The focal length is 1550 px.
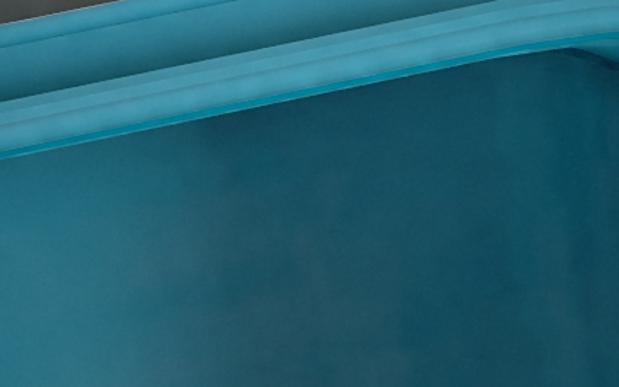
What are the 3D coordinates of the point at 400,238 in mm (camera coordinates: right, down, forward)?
(6, 3, 108)

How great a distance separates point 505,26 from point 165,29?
1.4cm

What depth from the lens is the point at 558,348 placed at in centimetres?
10.8

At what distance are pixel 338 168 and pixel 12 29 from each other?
0.051 meters

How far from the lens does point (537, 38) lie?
5.2 cm

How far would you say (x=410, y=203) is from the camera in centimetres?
10.8

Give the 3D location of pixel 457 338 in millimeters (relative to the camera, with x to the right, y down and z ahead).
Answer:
(10, 10, 109)

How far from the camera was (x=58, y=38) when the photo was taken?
60 mm

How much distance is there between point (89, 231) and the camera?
0.109 m

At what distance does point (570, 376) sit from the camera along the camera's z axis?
0.356 ft

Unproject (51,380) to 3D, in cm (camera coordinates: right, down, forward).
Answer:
(-1.8, 1.3, 10.9)

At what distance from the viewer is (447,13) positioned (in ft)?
0.172

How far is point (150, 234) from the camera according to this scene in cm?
10.9

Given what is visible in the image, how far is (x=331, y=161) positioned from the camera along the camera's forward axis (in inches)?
4.27
